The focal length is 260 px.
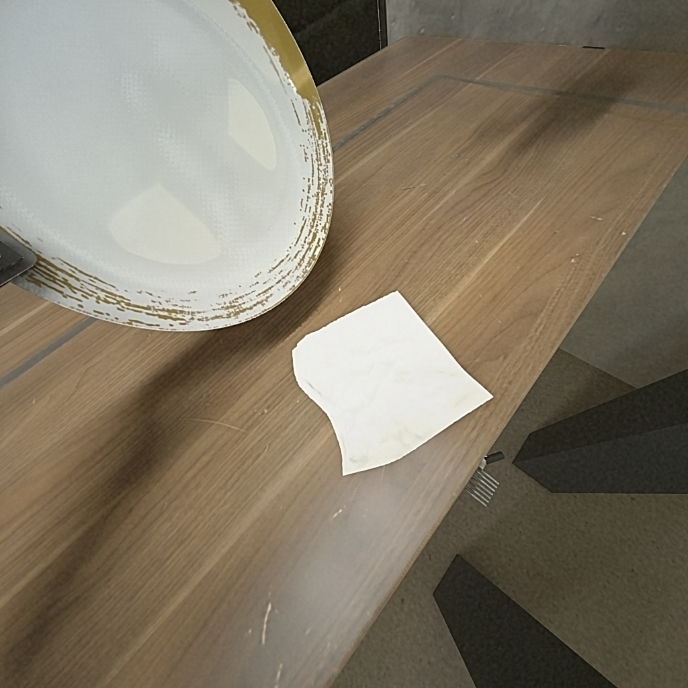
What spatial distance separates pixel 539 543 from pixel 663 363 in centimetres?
73.7

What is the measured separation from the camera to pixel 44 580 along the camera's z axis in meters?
0.22

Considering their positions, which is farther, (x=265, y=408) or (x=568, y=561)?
(x=568, y=561)

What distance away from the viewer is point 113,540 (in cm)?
22.6

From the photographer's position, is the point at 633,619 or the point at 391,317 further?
the point at 633,619

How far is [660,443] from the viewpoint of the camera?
46.1 centimetres

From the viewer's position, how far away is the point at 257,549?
0.688 feet

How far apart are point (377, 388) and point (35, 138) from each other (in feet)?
0.92

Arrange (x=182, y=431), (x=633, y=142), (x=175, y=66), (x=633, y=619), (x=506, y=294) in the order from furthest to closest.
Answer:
(x=633, y=619)
(x=633, y=142)
(x=506, y=294)
(x=182, y=431)
(x=175, y=66)

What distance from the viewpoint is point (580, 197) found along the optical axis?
352 mm

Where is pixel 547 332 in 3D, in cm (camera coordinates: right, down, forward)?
(20.5, -1.1, 26.5)

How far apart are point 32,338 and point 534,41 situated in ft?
3.77

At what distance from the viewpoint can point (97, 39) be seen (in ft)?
0.51

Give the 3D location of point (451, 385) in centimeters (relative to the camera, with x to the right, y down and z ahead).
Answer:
(10.1, 3.9, 24.6)

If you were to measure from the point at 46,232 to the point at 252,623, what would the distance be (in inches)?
11.34

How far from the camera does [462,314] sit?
0.29 meters

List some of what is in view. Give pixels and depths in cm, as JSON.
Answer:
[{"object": "white cloth", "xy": [408, 397], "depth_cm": 24.5}]

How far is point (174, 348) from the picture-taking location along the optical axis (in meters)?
0.32
